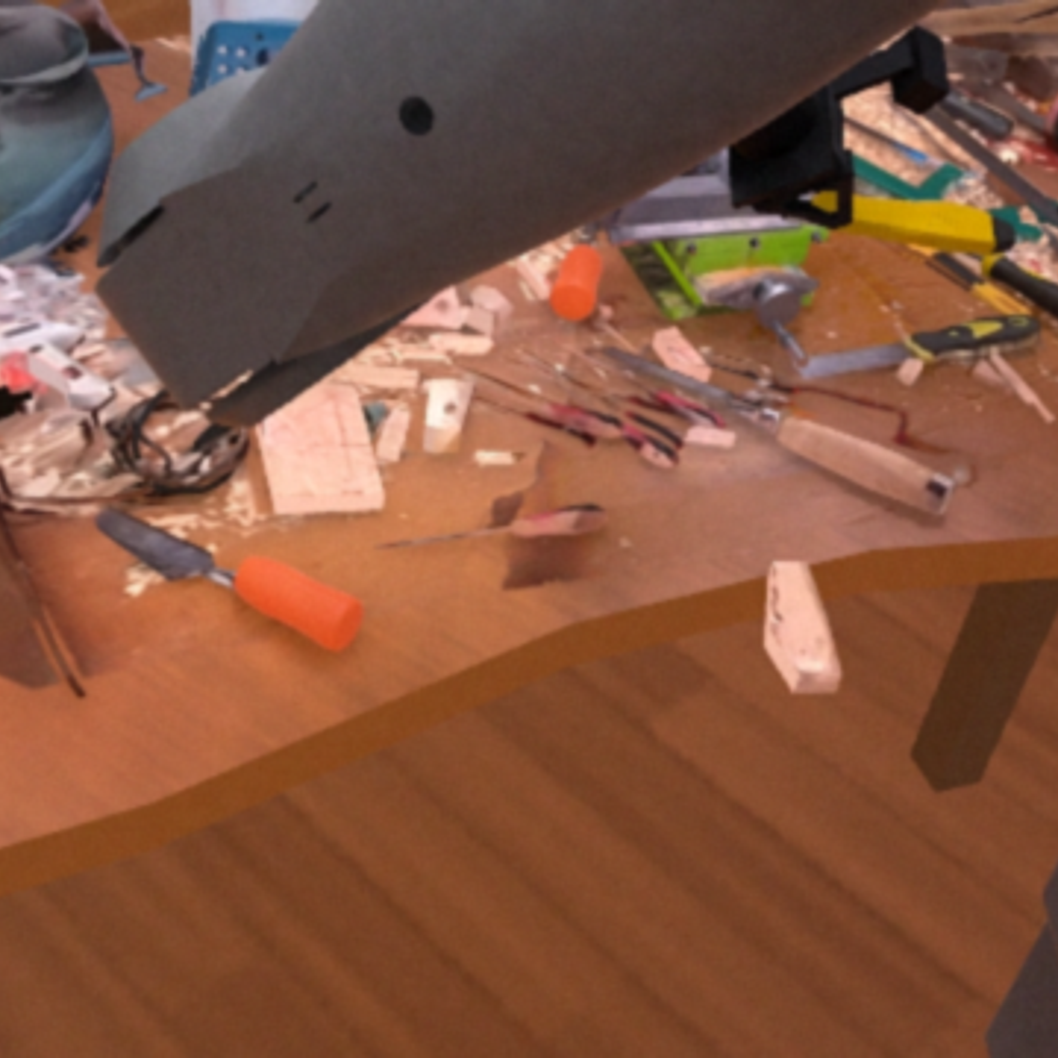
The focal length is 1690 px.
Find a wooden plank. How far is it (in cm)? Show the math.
Position in the image: (321, 448)
Edge pixels: (264, 467), (370, 442)
Span in the image = √((370 − 264)² + (467 − 442)²) = 109 px
Actual span ≈ 7.3 cm
Distance = focal length × actual span / span in the image = 1690 × 7.3 / 109 = 113.2 cm
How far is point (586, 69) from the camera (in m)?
0.429
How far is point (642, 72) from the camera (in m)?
0.426
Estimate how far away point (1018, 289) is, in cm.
133.0
